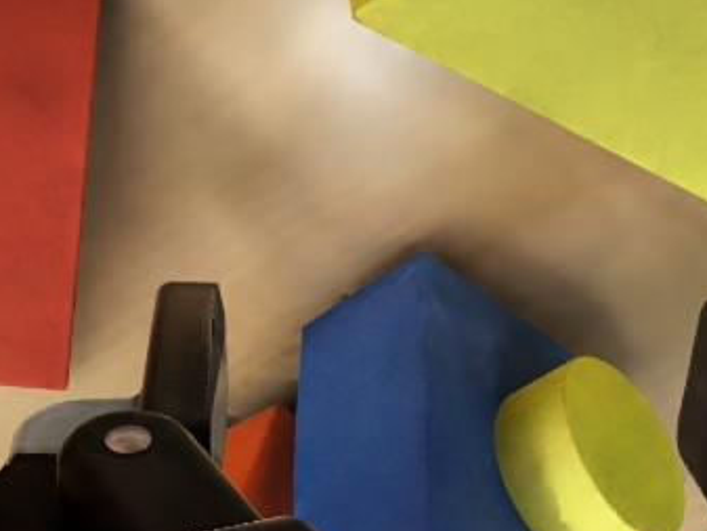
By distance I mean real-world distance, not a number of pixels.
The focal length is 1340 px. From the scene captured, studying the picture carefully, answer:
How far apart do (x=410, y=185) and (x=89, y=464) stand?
161 millimetres

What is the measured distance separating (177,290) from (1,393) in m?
0.15

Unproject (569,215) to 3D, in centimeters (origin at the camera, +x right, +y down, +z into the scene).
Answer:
(4.4, -1.0, 27.6)

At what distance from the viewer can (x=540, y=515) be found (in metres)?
0.25

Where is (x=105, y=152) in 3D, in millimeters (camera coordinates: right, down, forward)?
(-47, -21, 254)

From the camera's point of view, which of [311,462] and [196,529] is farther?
[311,462]

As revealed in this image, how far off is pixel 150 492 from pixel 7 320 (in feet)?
0.38

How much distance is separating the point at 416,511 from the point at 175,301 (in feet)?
0.31

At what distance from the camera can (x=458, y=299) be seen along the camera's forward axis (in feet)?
0.88

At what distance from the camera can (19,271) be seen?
8.62 inches

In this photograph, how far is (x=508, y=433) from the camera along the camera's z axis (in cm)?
25.3

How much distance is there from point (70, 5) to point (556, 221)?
0.356 ft

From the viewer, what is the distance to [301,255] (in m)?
0.28

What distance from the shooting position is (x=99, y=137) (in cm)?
25.2

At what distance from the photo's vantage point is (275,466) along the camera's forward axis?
28.1 cm

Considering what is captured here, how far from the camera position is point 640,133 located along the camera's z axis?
0.22 m

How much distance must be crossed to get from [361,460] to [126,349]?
0.219 feet

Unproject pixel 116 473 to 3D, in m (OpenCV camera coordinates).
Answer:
(-0.020, 0.017, 0.111)

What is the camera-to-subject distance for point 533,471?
246mm
